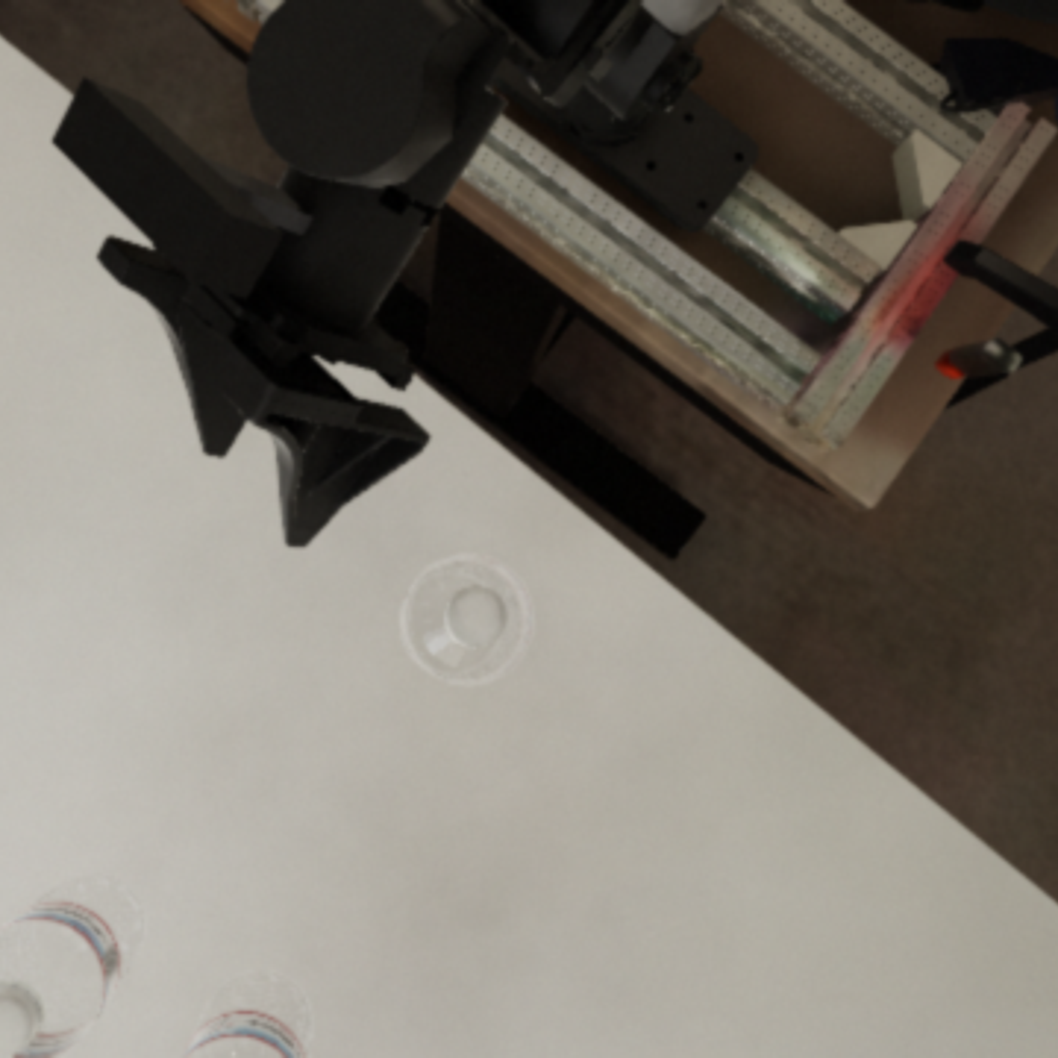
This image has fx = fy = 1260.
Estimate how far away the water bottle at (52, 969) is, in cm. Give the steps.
True size ≈ 6.1 cm
Edge pixels: (5, 922), (99, 1016)
Size in pixels = √((99 - 5)² + (1016 - 922)²) = 133 px
Distance = focal length × true size / size in pixels = 1260 × 6.1 / 133 = 57.8 cm
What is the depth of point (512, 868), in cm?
75.1
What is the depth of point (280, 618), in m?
0.752
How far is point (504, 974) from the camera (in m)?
0.745
